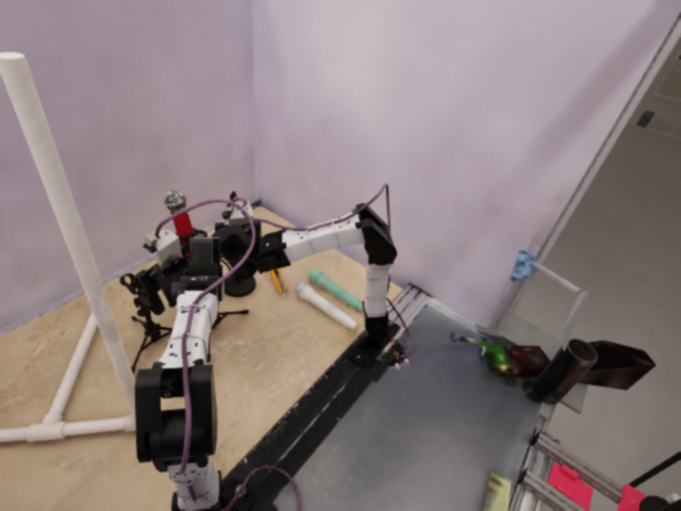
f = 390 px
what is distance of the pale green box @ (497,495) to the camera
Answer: 850 mm
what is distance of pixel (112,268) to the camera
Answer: 1239 mm
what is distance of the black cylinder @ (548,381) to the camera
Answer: 1030 mm
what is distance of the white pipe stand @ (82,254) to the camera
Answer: 558 mm
